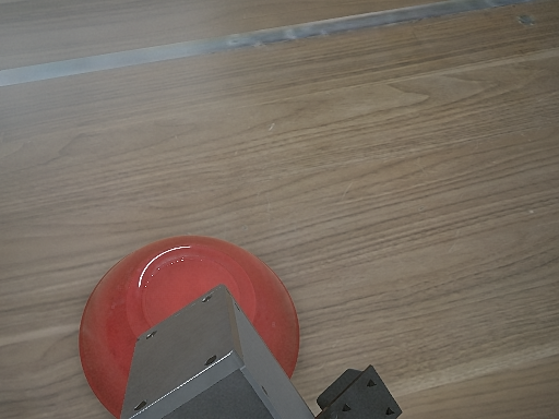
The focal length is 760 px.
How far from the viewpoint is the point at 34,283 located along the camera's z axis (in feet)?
1.843

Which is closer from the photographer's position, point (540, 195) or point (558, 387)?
point (558, 387)

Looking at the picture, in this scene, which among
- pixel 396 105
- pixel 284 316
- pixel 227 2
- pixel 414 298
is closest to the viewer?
pixel 284 316

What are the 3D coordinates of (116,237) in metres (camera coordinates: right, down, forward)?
(-0.126, 0.022, 0.589)

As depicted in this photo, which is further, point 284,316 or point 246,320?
point 284,316

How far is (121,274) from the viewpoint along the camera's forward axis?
0.526 metres

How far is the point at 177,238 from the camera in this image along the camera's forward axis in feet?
1.802

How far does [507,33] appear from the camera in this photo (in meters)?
0.757

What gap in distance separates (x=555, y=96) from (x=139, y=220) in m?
0.406

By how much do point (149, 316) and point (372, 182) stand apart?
23.9 cm

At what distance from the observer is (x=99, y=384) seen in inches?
20.22

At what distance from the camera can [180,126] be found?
2.142 ft

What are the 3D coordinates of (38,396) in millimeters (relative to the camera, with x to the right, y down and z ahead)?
(-164, 128, 518)

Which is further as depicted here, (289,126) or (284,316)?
(289,126)

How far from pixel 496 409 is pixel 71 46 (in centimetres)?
47.3

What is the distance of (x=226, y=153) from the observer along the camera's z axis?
0.643 metres

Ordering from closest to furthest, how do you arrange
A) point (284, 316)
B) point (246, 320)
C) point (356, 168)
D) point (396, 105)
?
1. point (246, 320)
2. point (284, 316)
3. point (356, 168)
4. point (396, 105)

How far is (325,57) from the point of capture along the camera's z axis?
714 millimetres

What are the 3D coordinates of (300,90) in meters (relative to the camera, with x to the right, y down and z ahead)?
(0.019, -0.108, 0.689)

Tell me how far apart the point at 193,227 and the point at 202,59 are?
0.587 ft

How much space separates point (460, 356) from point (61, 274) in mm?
303

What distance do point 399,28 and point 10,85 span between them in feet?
1.204

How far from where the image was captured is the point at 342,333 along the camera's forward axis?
566 millimetres
